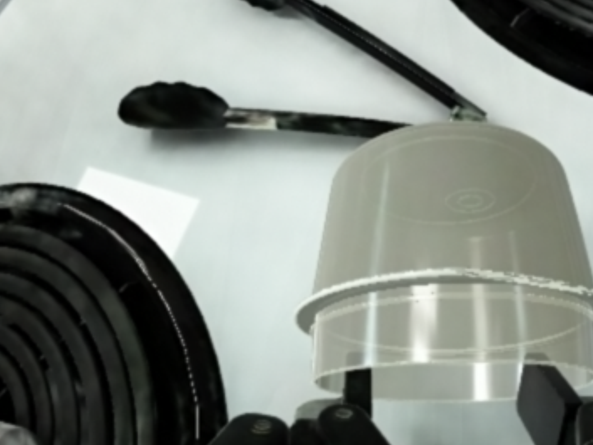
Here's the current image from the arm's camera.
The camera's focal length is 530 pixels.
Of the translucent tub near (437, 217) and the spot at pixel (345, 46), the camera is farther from the spot at pixel (345, 46).
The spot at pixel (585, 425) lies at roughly 4 in from the camera.
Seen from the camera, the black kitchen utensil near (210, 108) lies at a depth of 9 in.
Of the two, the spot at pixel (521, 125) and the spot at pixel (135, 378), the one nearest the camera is the spot at pixel (135, 378).
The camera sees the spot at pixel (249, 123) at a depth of 9 in.
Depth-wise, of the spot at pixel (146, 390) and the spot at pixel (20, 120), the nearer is the spot at pixel (146, 390).
